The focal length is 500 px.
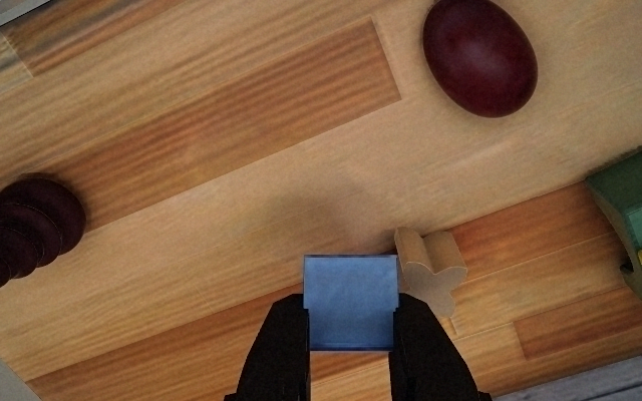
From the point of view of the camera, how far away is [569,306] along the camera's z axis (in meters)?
0.228

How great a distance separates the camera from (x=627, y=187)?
0.179 metres

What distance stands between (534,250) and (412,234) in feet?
0.181

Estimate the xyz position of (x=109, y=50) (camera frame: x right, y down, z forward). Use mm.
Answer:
(-73, -52, 173)

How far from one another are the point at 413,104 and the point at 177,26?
0.087 meters

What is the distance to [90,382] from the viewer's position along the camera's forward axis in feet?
0.819

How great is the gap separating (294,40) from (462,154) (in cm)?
7.7

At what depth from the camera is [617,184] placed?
0.599 feet

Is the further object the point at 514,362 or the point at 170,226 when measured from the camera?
the point at 514,362

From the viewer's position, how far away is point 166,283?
0.221m

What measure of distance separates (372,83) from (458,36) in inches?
1.32

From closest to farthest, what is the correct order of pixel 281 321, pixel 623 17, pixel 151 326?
1. pixel 281 321
2. pixel 623 17
3. pixel 151 326

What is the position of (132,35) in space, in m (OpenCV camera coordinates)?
(-0.064, -0.057, 0.171)

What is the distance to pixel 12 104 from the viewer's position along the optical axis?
0.598 ft

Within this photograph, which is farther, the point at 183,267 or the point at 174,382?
the point at 174,382

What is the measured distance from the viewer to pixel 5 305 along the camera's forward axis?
0.226 m

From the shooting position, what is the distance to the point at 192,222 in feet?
0.676

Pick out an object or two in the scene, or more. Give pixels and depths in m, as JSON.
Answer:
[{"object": "dark red egg", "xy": [472, 34], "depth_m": 0.160}, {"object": "blue block", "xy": [356, 291], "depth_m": 0.150}]
